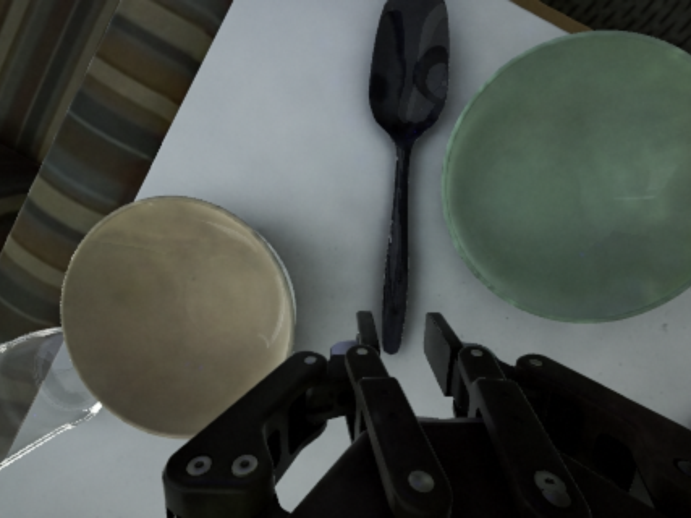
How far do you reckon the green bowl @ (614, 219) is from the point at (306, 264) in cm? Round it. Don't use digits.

Twenty-two centimetres

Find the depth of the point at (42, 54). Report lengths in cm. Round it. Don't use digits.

Fifty-three centimetres

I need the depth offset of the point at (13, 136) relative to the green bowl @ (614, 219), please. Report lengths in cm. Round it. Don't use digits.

Thirty-two centimetres

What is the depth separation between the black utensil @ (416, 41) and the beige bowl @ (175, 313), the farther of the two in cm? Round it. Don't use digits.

Four centimetres

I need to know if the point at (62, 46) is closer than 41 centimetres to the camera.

No

